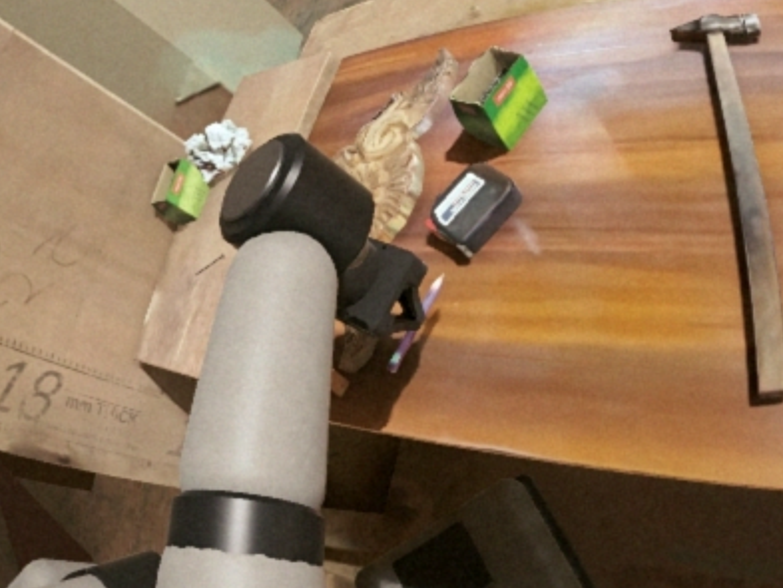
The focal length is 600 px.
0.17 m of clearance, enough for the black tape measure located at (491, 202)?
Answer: yes
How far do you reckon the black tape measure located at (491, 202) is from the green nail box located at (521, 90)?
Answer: ~0.130 m
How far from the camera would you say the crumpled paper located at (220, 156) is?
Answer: ~0.883 m
